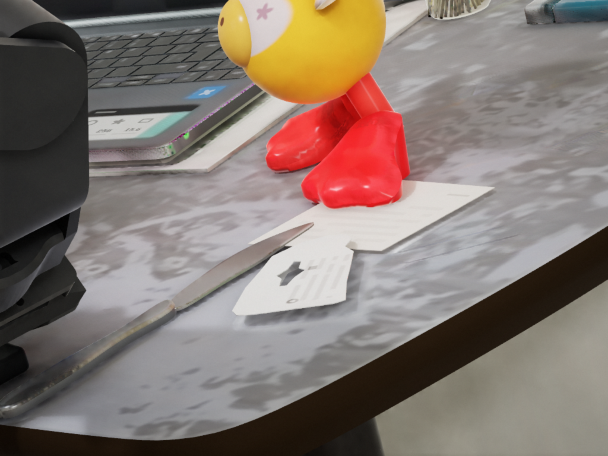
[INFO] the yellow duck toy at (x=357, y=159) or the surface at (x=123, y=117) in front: the yellow duck toy at (x=357, y=159)
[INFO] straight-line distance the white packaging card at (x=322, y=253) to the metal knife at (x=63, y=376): 13.8 cm
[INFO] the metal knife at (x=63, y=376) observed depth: 104.8 cm
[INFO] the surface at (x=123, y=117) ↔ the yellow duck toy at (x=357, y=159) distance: 23.5 cm
